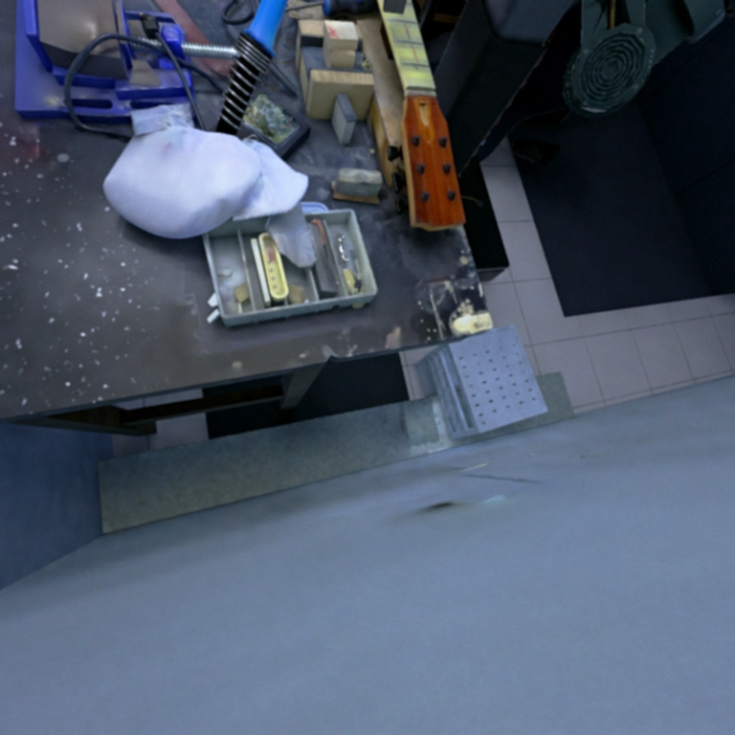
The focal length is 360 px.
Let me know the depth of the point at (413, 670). 18.6 centimeters.
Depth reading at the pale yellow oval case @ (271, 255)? 41.7 centimeters.
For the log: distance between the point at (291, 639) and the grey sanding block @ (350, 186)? 47.9 centimeters.
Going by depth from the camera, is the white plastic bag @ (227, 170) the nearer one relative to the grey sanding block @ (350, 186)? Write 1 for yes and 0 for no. 1
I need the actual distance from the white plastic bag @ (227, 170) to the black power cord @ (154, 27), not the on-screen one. 22.6 centimeters.
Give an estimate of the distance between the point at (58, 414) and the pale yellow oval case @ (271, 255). 46.7 centimeters.
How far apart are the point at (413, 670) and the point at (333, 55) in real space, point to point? 61.7 centimeters.
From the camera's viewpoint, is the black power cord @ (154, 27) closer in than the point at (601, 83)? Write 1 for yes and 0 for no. 0
